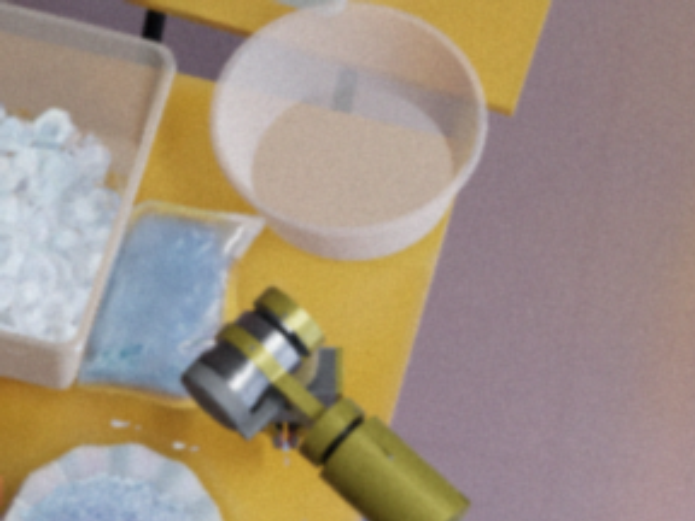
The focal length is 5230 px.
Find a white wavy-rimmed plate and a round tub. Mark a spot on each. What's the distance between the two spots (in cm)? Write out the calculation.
White wavy-rimmed plate: at (66, 473), depth ≈ 450.0 cm
Round tub: at (370, 179), depth ≈ 463.7 cm
Offset across the image ≈ 36.4 cm
Depth offset = 463.7 - 450.0 = 13.7 cm
Distance = √(offset across the image² + depth offset²) = √(36.4² + 13.7²) = 38.9 cm
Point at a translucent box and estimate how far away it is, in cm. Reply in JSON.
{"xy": [92, 63], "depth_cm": 455.0}
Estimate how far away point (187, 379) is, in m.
4.094
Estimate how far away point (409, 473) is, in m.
4.081
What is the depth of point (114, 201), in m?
4.586
